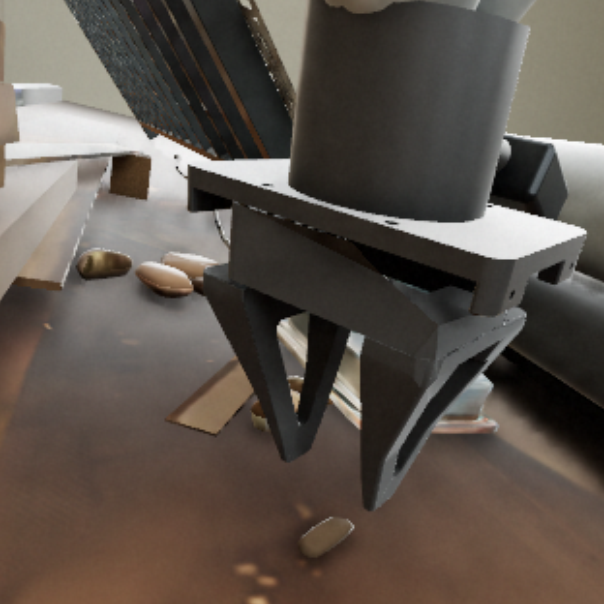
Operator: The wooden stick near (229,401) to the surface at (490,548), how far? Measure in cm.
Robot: About 15.8 cm
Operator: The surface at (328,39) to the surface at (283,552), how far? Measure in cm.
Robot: About 16.9 cm
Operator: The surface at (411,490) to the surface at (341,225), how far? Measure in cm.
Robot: About 17.6 cm
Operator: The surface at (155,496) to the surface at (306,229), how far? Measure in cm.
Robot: About 13.9 cm
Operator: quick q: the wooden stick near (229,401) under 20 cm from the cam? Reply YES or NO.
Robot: NO
